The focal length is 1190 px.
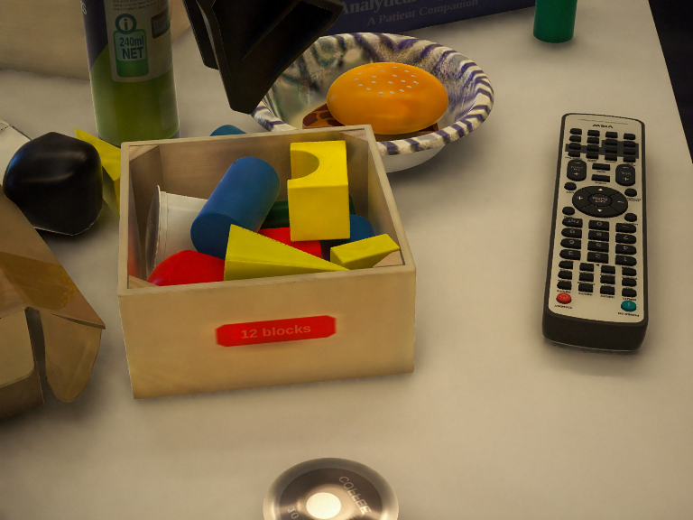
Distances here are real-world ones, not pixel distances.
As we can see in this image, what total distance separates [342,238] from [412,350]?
70 millimetres

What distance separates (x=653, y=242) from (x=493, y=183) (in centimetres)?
10.1

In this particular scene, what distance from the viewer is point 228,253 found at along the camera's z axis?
526 mm

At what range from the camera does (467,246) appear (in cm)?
64.9

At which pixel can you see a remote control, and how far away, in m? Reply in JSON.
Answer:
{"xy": [585, 304], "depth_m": 0.574}

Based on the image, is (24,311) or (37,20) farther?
(37,20)

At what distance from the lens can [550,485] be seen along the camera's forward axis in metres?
0.51

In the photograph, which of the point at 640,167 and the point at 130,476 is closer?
the point at 130,476

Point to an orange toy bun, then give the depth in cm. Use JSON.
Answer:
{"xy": [407, 106], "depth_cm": 69.8}

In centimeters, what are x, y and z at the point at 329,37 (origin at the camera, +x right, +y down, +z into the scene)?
(-1.1, -14.4, 77.1)

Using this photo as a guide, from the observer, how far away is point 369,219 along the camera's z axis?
0.64 meters

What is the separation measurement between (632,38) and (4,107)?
1.444 ft

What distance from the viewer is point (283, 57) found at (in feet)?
1.90

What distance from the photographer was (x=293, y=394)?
553 mm

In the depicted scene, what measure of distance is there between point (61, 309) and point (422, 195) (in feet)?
0.78

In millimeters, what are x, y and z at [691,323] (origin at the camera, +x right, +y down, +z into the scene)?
(172, 32, 595)

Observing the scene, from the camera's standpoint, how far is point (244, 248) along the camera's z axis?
53.0cm

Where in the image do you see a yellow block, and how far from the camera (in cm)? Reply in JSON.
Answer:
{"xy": [309, 196], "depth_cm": 57.7}

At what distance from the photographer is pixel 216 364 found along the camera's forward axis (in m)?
0.54
